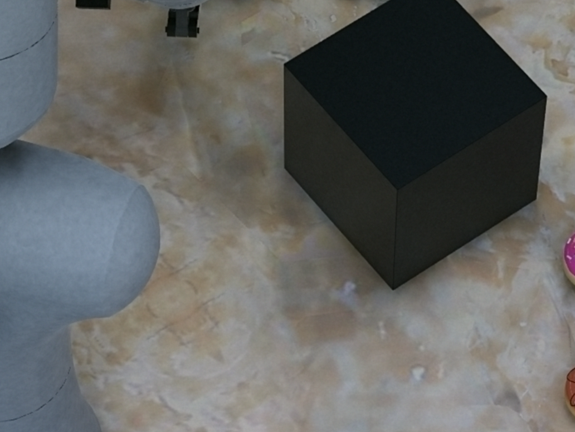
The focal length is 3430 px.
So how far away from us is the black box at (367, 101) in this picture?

2.63 m.

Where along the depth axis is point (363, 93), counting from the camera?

2.63 m.

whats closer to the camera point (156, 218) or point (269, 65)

Point (156, 218).

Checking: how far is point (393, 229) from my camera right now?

2.63 m.

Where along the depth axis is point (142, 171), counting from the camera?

2.77 m.

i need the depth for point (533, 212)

2.75 m.

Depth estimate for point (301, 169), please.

2.74 m.

